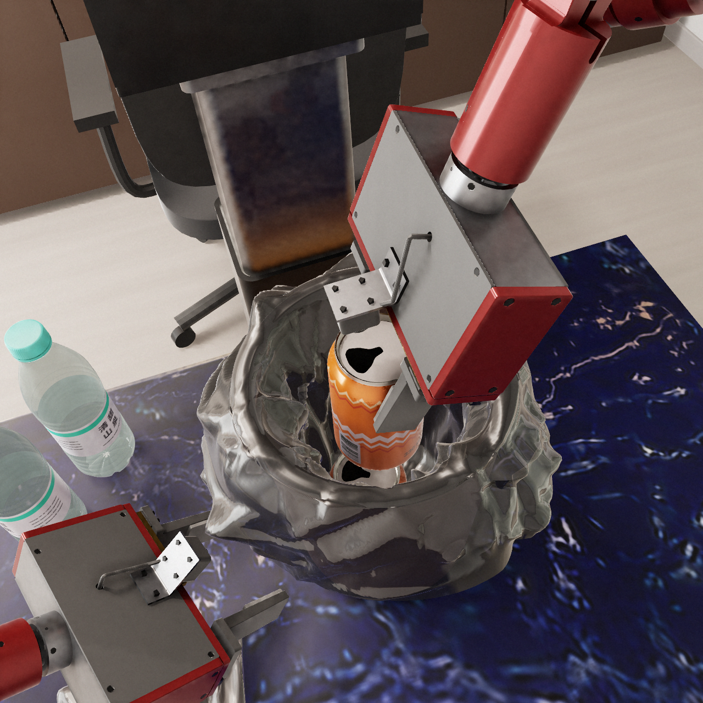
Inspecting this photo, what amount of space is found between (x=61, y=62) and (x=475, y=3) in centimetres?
114.0

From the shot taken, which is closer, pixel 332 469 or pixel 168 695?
pixel 168 695

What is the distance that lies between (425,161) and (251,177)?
0.41 m

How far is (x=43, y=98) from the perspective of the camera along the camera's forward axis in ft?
6.05

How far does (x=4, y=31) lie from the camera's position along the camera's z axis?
169.2 cm

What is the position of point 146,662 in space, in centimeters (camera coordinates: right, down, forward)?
(-13.1, 19.9, 45.8)

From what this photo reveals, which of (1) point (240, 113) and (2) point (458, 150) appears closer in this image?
(2) point (458, 150)

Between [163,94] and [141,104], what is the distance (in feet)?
0.12

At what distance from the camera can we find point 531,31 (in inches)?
11.46

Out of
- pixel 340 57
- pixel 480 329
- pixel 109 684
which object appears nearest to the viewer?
pixel 480 329

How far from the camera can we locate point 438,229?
1.173ft

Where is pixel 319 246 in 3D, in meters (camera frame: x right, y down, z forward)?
(-0.039, -0.125, 0.858)

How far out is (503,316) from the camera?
329 mm

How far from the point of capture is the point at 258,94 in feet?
2.22

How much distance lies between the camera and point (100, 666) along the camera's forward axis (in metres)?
0.44

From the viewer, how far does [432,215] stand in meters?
0.36

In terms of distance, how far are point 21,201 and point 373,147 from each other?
192.1 centimetres
